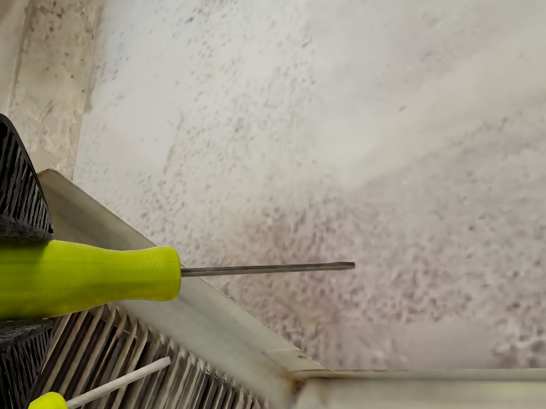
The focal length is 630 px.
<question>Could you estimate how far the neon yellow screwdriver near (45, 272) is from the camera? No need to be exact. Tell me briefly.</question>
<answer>About 18 centimetres.</answer>
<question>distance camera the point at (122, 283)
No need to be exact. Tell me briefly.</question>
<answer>19 centimetres from the camera.</answer>
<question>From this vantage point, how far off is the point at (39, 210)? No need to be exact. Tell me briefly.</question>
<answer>It's roughly 18 centimetres from the lens.</answer>
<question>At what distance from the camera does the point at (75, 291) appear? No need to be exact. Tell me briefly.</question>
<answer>The camera is 18 centimetres from the point at (75, 291).</answer>
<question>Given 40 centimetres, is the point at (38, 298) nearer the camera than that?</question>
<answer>Yes.</answer>
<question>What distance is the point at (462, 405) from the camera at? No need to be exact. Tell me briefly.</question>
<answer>I'd estimate 39 centimetres.</answer>
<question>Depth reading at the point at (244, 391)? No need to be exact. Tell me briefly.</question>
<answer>That's 44 centimetres.</answer>
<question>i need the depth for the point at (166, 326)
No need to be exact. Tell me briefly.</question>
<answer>41 centimetres from the camera.</answer>
